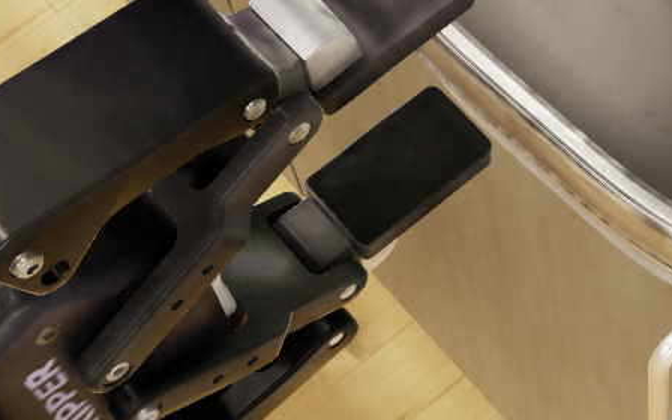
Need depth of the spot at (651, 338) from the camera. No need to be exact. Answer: 0.80 metres
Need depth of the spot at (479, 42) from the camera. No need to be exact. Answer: 0.44 metres
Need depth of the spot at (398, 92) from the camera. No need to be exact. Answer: 0.89 metres
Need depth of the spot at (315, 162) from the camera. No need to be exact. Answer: 1.19 metres
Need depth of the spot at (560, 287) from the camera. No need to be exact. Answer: 0.88 metres
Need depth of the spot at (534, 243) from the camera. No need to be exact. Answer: 0.86 metres
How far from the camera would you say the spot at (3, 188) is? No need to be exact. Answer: 0.31 metres
